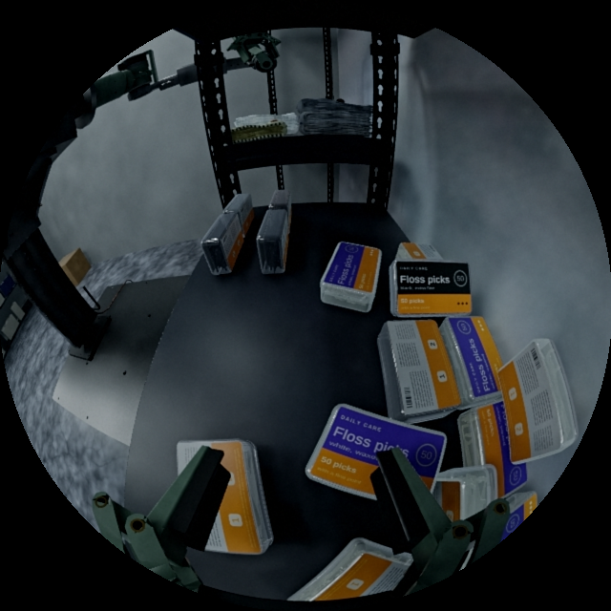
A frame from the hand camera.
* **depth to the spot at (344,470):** 100 millimetres
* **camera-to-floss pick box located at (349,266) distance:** 225 millimetres
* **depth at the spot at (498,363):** 132 millimetres
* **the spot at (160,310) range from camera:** 513 millimetres
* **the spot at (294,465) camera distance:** 126 millimetres
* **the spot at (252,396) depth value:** 164 millimetres
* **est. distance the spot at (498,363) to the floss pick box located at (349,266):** 186 millimetres
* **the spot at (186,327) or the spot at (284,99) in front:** the spot at (186,327)
